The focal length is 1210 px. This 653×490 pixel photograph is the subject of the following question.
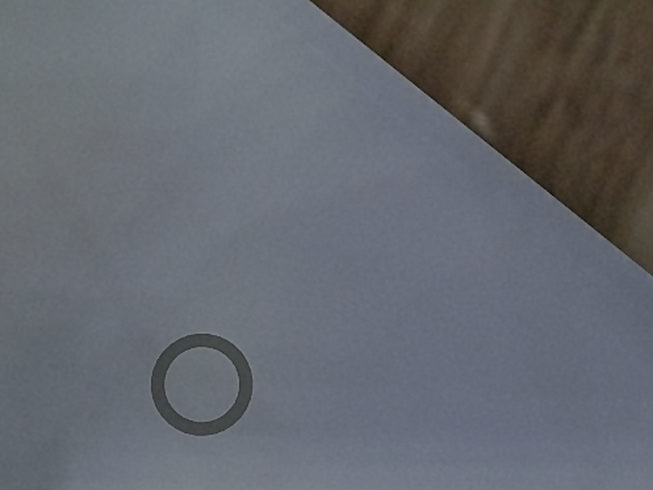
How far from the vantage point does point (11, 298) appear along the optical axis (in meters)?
0.12

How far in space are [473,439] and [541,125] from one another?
0.05 m

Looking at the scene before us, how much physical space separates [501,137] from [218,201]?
1.84 inches

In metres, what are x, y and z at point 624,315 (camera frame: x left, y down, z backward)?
(-0.030, 0.007, -0.125)

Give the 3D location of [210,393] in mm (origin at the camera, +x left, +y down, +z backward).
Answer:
(12, 15, -122)

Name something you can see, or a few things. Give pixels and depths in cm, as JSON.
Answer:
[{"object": "white box", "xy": [66, 233], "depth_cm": 12.3}]

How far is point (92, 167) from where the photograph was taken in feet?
0.41

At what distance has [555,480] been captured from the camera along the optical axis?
123 mm

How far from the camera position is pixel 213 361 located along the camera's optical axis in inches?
4.82

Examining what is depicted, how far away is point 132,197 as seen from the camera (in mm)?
124

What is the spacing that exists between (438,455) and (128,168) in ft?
0.14

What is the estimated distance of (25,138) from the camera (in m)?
0.12

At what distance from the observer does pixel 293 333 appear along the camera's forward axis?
4.85 inches

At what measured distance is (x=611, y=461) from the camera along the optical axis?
0.12 meters
